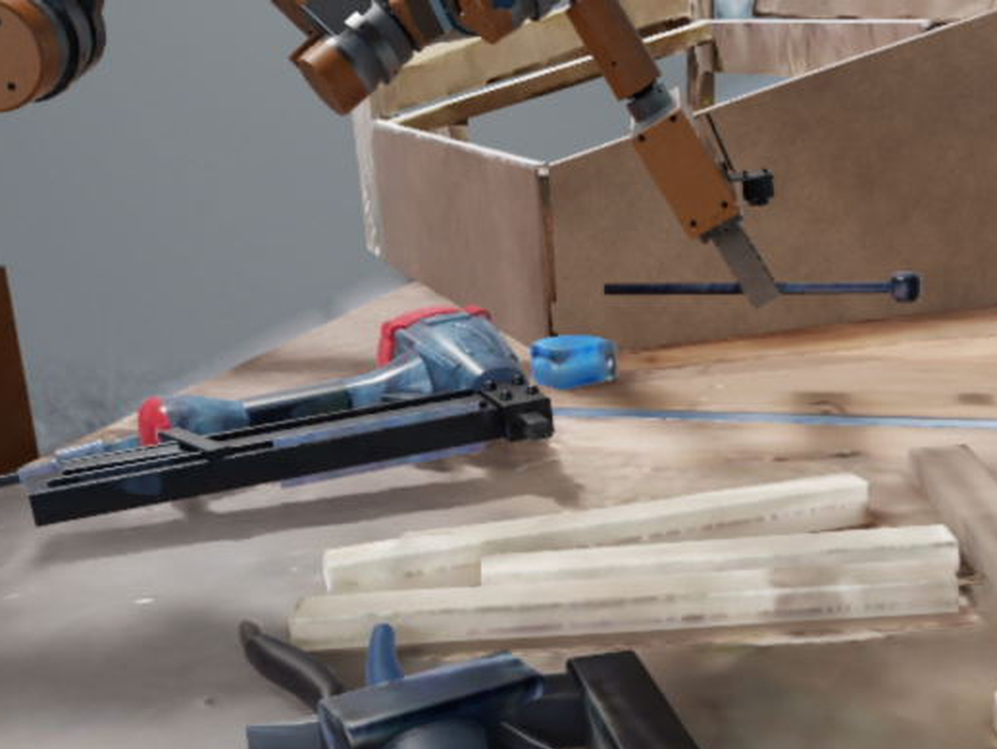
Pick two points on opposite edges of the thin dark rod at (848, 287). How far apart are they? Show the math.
Real span ≈ 11.5 cm
Edges: (777, 287), (921, 287)
Span in pixels = 921 − 777 = 144 px
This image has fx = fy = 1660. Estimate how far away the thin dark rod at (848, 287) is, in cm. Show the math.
Depth = focal length × real span ÷ span in pixels = 1660 × 11.5 ÷ 144 = 132.6 cm
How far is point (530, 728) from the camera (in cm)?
72.2
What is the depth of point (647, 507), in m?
0.994
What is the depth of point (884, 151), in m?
1.595
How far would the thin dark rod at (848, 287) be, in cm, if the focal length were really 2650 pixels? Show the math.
Depth = focal length × real span ÷ span in pixels = 2650 × 11.5 ÷ 144 = 211.6 cm
